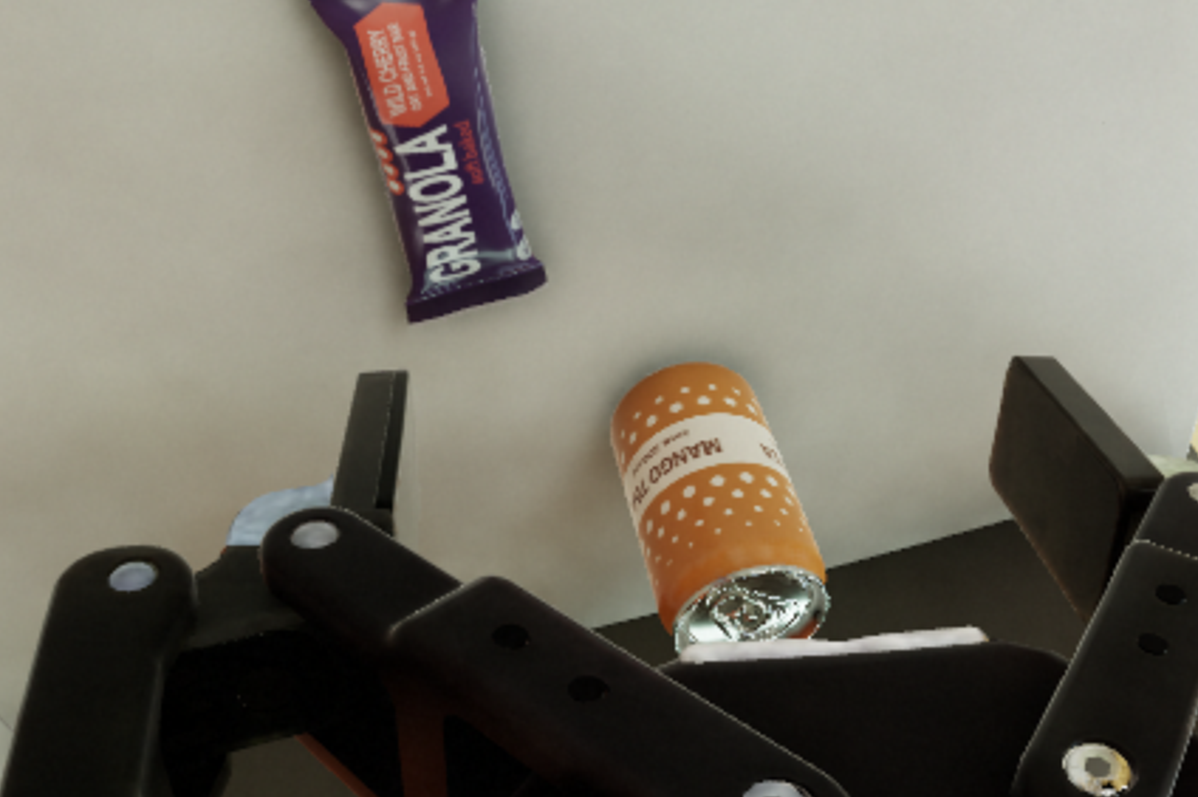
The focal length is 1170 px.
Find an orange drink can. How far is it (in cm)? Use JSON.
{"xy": [755, 549], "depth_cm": 35.9}
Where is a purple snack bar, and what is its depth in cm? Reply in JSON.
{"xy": [408, 72], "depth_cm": 30.7}
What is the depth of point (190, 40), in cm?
30.6
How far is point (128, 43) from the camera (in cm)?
30.3
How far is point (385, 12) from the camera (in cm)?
29.7
